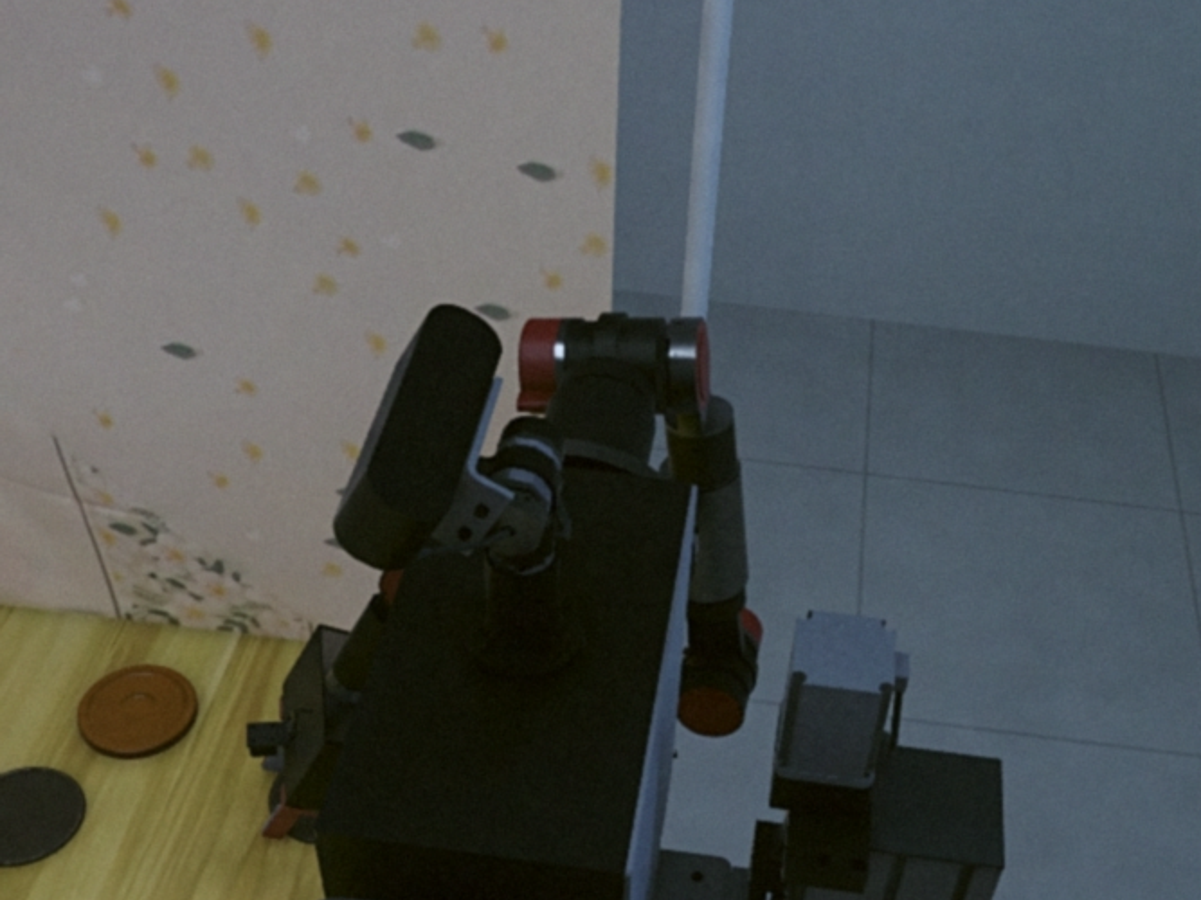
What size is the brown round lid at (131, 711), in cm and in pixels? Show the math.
Actual size ≈ 11.2 cm
Edge pixels: (77, 711), (197, 711)
Apparent size = 197 − 77 = 120 px
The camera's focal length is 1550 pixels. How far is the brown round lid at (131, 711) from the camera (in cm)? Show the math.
Depth = focal length × actual size ÷ apparent size = 1550 × 11.2 ÷ 120 = 144.7 cm
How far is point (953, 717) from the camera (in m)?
2.55
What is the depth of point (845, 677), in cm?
83.0
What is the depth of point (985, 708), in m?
2.57
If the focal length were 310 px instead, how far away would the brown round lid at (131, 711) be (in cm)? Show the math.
Depth = focal length × actual size ÷ apparent size = 310 × 11.2 ÷ 120 = 28.9 cm
